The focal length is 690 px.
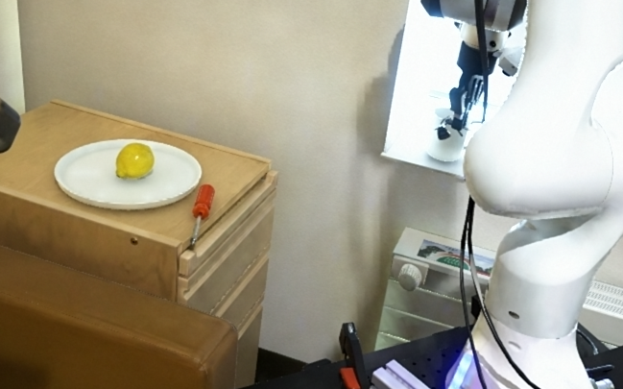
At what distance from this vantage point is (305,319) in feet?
5.932

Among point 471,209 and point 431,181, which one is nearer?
point 471,209

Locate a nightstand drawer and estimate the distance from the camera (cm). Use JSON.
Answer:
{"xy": [254, 282], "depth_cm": 158.2}

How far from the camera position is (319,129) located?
1.562 metres

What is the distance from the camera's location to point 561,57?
2.099ft

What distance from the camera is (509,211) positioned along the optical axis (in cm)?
65.2

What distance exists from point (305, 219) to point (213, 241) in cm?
43.0

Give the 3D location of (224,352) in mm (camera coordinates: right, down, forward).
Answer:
(-129, 237, 1062)

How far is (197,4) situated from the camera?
154.2 cm

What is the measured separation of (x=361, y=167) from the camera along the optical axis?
1.564 m

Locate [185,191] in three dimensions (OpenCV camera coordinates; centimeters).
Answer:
(-23.3, -0.7, 131.6)

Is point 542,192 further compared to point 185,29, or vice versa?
point 185,29

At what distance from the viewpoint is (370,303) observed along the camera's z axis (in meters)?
1.714

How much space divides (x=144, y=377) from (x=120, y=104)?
858 millimetres

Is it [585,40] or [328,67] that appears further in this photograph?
[328,67]

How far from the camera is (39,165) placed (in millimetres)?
1383

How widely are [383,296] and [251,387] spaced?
2.650 feet

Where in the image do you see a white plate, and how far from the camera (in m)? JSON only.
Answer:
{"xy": [89, 176], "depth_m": 1.347}

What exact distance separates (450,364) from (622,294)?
0.654 metres
